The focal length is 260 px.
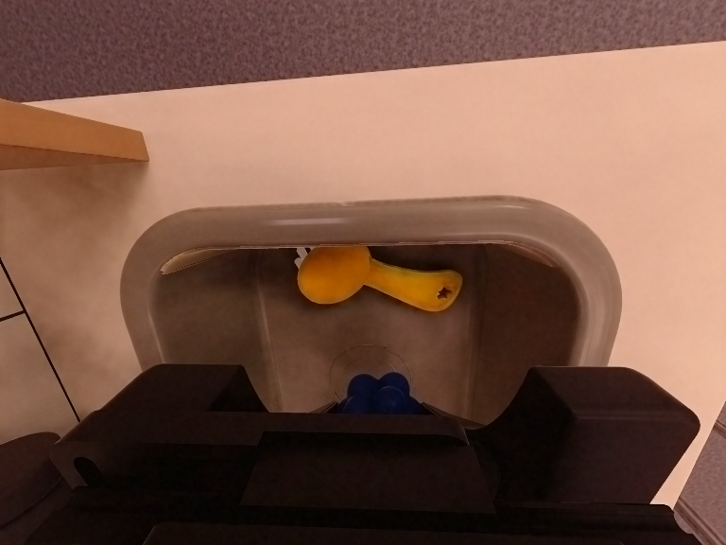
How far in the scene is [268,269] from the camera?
0.160 m

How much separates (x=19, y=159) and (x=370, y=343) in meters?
0.161

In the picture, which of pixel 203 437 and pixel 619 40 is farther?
pixel 619 40

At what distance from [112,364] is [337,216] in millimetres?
124

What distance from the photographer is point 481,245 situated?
14.0 centimetres

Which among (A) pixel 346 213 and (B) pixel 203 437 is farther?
(A) pixel 346 213

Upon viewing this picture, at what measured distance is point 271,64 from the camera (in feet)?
2.044

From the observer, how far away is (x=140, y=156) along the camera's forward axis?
0.082 meters

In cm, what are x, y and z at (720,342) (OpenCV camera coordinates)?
(12.2, 2.4, 8.8)

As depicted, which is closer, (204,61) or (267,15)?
(267,15)

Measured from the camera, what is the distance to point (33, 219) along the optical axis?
9.6 cm

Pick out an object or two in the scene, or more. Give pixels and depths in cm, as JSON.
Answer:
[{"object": "yellow brush", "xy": [348, 277], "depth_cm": 12.9}]

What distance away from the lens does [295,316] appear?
0.169 m

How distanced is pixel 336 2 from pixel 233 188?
756mm

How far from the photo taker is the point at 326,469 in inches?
1.29

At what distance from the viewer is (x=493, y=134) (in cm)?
7.5

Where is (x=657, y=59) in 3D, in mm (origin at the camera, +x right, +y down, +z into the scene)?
(76, -55, 66)

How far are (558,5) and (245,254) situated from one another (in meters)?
0.834
